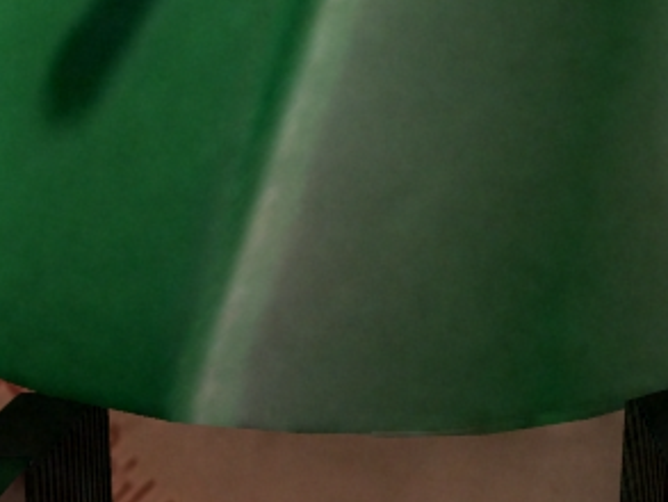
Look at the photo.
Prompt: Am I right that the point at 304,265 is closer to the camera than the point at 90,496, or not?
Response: Yes

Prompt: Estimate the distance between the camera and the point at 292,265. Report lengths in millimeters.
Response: It's roughly 78 mm from the lens.

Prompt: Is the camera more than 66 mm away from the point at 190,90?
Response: Yes

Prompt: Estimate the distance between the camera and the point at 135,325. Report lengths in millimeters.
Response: Estimated at 81 mm.

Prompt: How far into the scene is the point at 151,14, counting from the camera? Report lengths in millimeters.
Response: Roughly 86 mm from the viewpoint.

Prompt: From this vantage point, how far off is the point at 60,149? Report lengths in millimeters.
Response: Approximately 85 mm.

